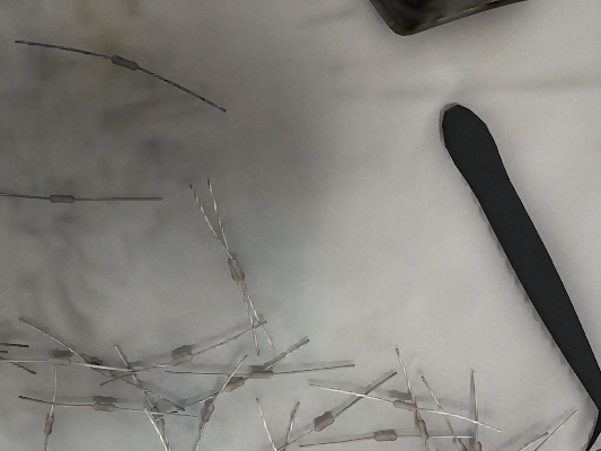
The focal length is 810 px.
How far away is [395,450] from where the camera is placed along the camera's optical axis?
0.253 metres

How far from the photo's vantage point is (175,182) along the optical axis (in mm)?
224

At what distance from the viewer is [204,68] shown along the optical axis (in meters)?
0.211

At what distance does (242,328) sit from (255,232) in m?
0.031

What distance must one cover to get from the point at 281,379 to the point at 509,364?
0.068 m

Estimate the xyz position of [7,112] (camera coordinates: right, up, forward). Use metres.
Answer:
(-0.079, 0.030, 0.220)

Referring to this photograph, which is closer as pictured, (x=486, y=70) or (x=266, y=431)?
(x=486, y=70)

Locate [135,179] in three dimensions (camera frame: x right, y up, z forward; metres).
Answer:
(-0.045, 0.013, 0.225)

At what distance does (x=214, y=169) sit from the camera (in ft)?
0.727

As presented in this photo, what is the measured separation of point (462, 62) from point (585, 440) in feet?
0.402

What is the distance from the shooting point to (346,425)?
0.250 meters

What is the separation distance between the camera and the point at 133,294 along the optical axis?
0.239m

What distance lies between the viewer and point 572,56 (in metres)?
0.202

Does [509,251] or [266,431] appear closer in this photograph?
[509,251]

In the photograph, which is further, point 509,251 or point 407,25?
point 509,251

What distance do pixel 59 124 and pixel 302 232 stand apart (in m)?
0.072

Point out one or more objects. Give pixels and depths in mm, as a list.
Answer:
- black tweezers (513, 230): 214 mm
- small wired component (118, 61): 209 mm
- straight resistor (62, 361): 243 mm

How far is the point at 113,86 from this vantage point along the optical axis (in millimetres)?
215
